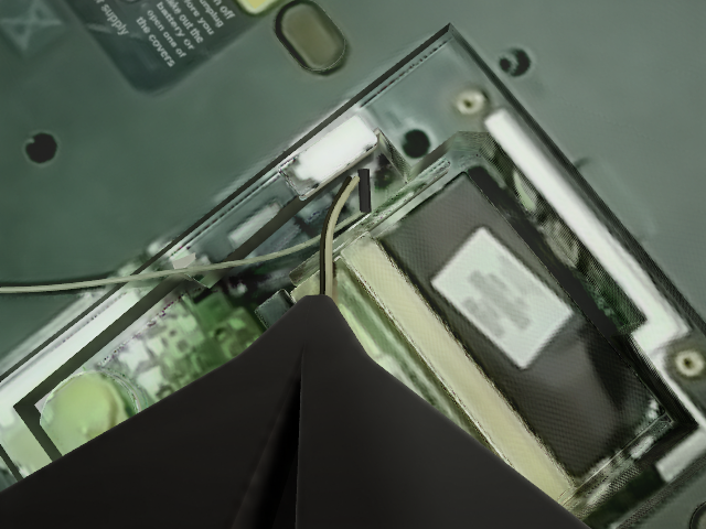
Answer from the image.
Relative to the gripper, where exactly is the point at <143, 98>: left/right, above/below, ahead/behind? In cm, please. 3.7 centimeters to the left; 2.1 centimeters up; 5.0 centimeters forward
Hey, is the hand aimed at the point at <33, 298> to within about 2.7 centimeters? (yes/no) no
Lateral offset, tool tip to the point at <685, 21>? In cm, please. 7.3 centimeters to the right
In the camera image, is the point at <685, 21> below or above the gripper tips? above
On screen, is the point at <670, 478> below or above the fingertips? below
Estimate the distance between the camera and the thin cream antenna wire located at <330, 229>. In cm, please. about 14.7 centimeters
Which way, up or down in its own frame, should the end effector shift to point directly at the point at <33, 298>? down
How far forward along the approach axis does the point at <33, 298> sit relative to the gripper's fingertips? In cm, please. about 2.6 centimeters
